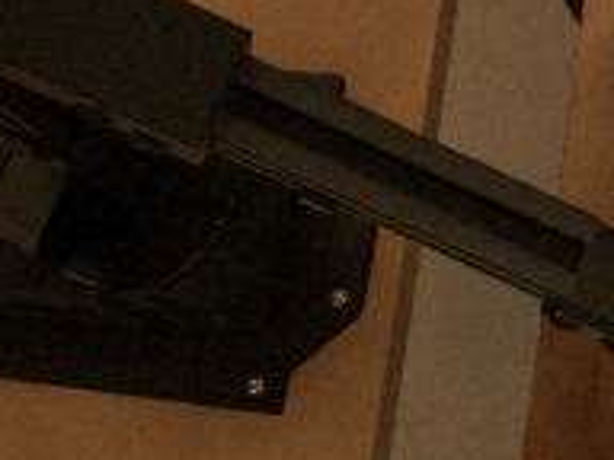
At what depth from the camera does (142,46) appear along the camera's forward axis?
32.3cm

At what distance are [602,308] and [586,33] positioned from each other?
34.0 cm

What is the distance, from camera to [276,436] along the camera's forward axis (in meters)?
0.665

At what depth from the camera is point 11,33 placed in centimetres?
32.2

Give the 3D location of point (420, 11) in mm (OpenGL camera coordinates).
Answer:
(52, 100, -697)

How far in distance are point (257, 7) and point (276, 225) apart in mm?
132

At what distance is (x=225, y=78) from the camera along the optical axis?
0.323 meters

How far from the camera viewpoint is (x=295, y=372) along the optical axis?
67.0 cm

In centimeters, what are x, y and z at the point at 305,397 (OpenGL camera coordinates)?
(-0.1, -7.3, -66.5)

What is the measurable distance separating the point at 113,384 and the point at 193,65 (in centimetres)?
39.6

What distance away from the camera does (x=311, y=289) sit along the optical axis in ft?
2.203

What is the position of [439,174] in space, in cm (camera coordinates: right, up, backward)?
(2.9, 1.2, -32.8)

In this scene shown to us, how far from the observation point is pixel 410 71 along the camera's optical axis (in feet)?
2.262

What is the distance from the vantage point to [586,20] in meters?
0.650

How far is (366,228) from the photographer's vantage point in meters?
0.669
